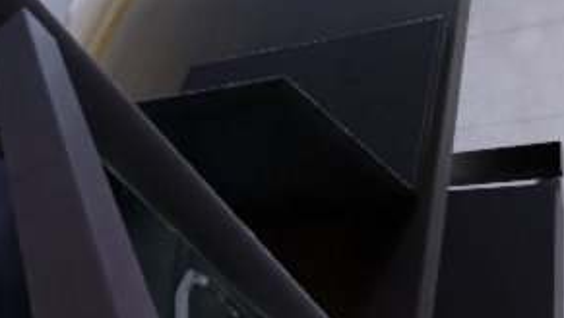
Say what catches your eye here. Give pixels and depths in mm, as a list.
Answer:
- black angular panel (311,127): 537 mm

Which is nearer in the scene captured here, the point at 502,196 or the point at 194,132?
the point at 194,132

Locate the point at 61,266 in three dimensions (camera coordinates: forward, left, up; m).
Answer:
(0.154, 0.049, -0.024)

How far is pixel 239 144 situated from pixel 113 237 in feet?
1.393

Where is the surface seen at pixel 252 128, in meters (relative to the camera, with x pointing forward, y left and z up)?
(0.553, 0.023, 0.024)

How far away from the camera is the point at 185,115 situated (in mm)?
542

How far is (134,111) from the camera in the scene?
0.312 m

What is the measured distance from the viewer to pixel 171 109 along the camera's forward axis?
0.534 meters

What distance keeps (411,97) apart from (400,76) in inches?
1.54

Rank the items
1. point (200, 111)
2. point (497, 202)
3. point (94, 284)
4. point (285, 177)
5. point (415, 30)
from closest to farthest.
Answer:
point (94, 284) < point (200, 111) < point (285, 177) < point (415, 30) < point (497, 202)

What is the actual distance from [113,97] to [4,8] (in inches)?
2.38

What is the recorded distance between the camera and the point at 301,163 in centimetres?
61.8

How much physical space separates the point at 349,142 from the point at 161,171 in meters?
0.258

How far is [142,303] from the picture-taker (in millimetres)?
152

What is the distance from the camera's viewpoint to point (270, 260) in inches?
15.76

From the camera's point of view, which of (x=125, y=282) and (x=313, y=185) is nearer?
(x=125, y=282)

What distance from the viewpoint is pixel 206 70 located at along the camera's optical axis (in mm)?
959

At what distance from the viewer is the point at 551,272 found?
1139 mm
